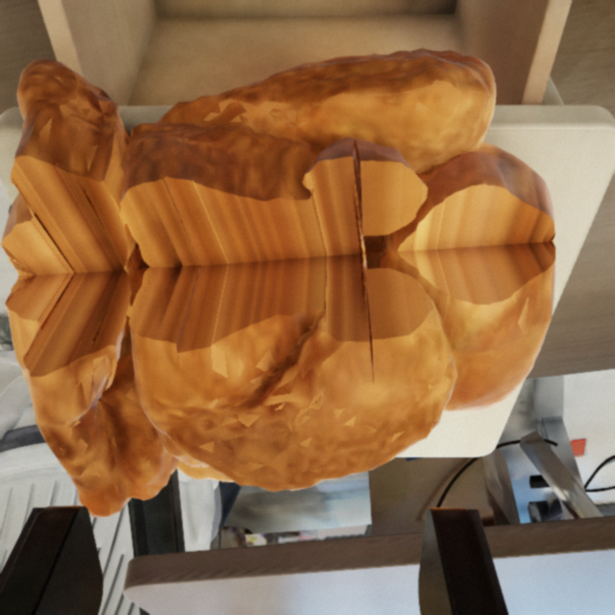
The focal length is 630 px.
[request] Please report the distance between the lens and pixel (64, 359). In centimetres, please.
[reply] 10.7 cm
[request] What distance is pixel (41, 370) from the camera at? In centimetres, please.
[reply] 10.6 cm
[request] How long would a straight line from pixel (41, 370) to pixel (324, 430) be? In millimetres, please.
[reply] 49 mm
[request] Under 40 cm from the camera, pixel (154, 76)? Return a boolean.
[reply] True
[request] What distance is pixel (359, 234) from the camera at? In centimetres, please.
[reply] 12.1 cm
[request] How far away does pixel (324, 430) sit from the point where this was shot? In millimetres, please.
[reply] 112 mm
